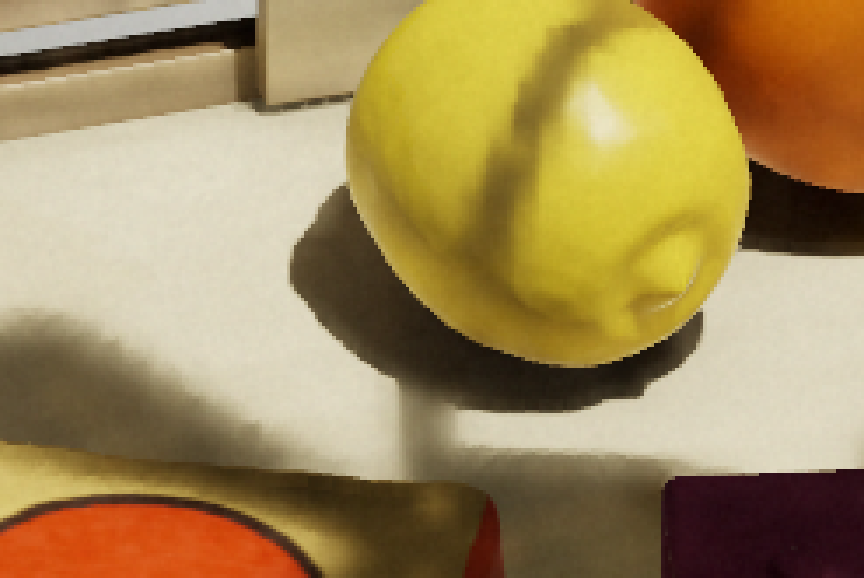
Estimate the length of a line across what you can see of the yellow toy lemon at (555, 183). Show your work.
Physical span ~ 5.8 cm
Endpoints: (349, 183), (747, 183)
Span in pixels = 747 - 349 = 398 px
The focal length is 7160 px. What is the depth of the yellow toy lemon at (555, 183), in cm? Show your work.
Distance = focal length * physical span / span in pixels = 7160 * 5.8 / 398 = 104.3 cm
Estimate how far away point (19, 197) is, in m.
1.07
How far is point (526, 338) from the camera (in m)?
1.02
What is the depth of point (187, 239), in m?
1.06
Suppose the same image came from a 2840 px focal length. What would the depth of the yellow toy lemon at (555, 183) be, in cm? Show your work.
Distance = focal length * physical span / span in pixels = 2840 * 5.8 / 398 = 41.4 cm
